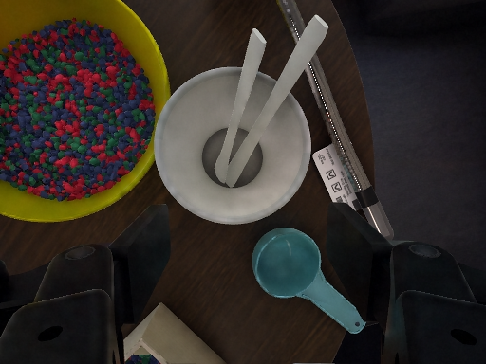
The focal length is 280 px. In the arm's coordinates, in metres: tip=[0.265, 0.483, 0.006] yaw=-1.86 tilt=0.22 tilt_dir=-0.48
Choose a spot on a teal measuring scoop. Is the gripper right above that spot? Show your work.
Teal measuring scoop: pixel (277, 263)
Going straight down, the gripper lands at: (240, 202)
Error right in the image ~ 0.038 m
Error up in the image ~ -0.065 m
Image right, in the arm's axes = (cos(yaw), sin(yaw)) = (cos(-1.86), sin(-1.86)) = (-0.285, -0.958)
Image up, in the arm's axes = (-sin(yaw), cos(yaw)) = (0.958, -0.285)
Move = error right * image right + error up * image up = 0.038 * (-0.285, -0.958) + (-0.065) * (0.958, -0.285) = (-0.073, -0.018) m
New position = tip + move = (0.265, 0.483) + (-0.073, -0.018) = (0.192, 0.465) m
Distance to move = sqrt((-0.073)**2 + (-0.018)**2) = 0.075 m
Lined up (within 0.02 m)? 0.075 >= 0.02, so no
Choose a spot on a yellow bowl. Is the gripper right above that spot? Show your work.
Yellow bowl: pixel (131, 28)
Going straight down, the gripper lands at: (240, 202)
Error right in the image ~ -0.081 m
Error up in the image ~ 0.128 m
Image right, in the arm's axes = (cos(yaw), sin(yaw)) = (cos(-1.86), sin(-1.86)) = (-0.285, -0.958)
Image up, in the arm's axes = (-sin(yaw), cos(yaw)) = (0.958, -0.285)
Move = error right * image right + error up * image up = -0.081 * (-0.285, -0.958) + 0.128 * (0.958, -0.285) = (0.146, 0.041) m
New position = tip + move = (0.265, 0.483) + (0.146, 0.041) = (0.411, 0.524) m
Distance to move = sqrt(0.146**2 + 0.041**2) = 0.152 m
Lined up (within 0.02 m)? 0.152 >= 0.02, so no
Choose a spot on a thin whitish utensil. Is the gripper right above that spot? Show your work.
Thin whitish utensil: pixel (259, 46)
Going straight down, the gripper lands at: (240, 202)
Error right in the image ~ 0.006 m
Error up in the image ~ 0.079 m
Image right, in the arm's axes = (cos(yaw), sin(yaw)) = (cos(-1.86), sin(-1.86)) = (-0.285, -0.958)
Image up, in the arm's axes = (-sin(yaw), cos(yaw)) = (0.958, -0.285)
Move = error right * image right + error up * image up = 0.006 * (-0.285, -0.958) + 0.079 * (0.958, -0.285) = (0.074, -0.028) m
New position = tip + move = (0.265, 0.483) + (0.074, -0.028) = (0.339, 0.455) m
Distance to move = sqrt(0.074**2 + (-0.028)**2) = 0.079 m
Lined up (within 0.02 m)? 0.079 >= 0.02, so no
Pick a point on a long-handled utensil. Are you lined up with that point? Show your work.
Long-handled utensil: pixel (342, 169)
Going straight down, the gripper lands at: (240, 202)
Error right in the image ~ 0.099 m
Error up in the image ~ 0.026 m
Image right, in the arm's axes = (cos(yaw), sin(yaw)) = (cos(-1.86), sin(-1.86)) = (-0.285, -0.958)
Image up, in the arm's axes = (-sin(yaw), cos(yaw)) = (0.958, -0.285)
Move = error right * image right + error up * image up = 0.099 * (-0.285, -0.958) + 0.026 * (0.958, -0.285) = (-0.003, -0.102) m
New position = tip + move = (0.265, 0.483) + (-0.003, -0.102) = (0.262, 0.381) m
Distance to move = sqrt((-0.003)**2 + (-0.102)**2) = 0.102 m
Lined up (within 0.02 m)? 0.102 >= 0.02, so no
